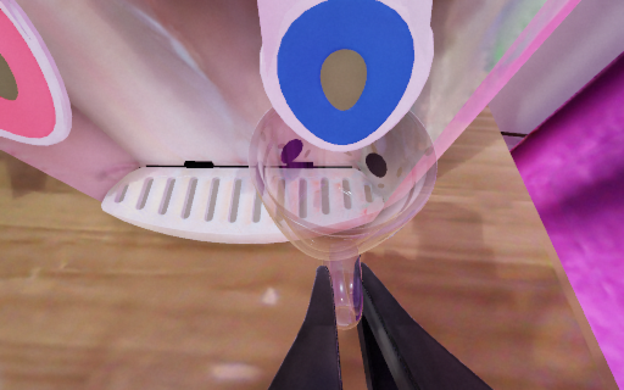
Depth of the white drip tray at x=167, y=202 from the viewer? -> 18.2 centimetres.
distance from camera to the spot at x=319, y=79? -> 6.8 centimetres.
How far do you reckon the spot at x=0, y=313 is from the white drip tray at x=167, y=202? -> 12.6 centimetres.
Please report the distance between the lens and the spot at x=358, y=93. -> 7.0 centimetres.
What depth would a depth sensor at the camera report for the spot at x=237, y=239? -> 17.5 centimetres.
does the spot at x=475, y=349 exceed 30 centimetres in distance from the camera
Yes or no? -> No.
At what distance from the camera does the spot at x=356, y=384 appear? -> 14.6 centimetres.
